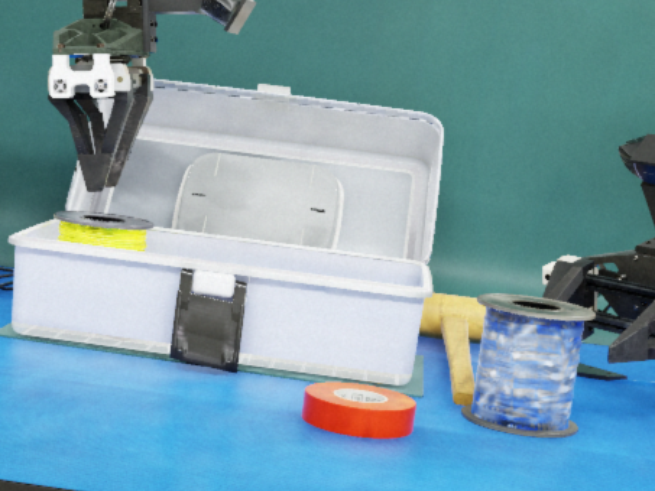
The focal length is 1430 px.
Of the two, the surface at (x=434, y=439) and the surface at (x=366, y=139), the farther is the surface at (x=366, y=139).
Of the two, the orange-red tape roll at pixel (x=372, y=410) and the plastic toolbox at pixel (x=260, y=282), the farther is the plastic toolbox.
Of the two, the blue spool at pixel (x=514, y=335) and the surface at (x=229, y=139), the farther is the surface at (x=229, y=139).
Of the two, the surface at (x=260, y=39) and the surface at (x=86, y=218), the farther is the surface at (x=260, y=39).
Seen from the camera, the surface at (x=386, y=72) lies at a depth of 1403 mm.
In camera coordinates, the surface at (x=143, y=315) has a depth of 1051 mm.
The orange-red tape roll at pixel (x=372, y=410) and the blue spool at pixel (x=514, y=335) sit about 125 mm from each other.
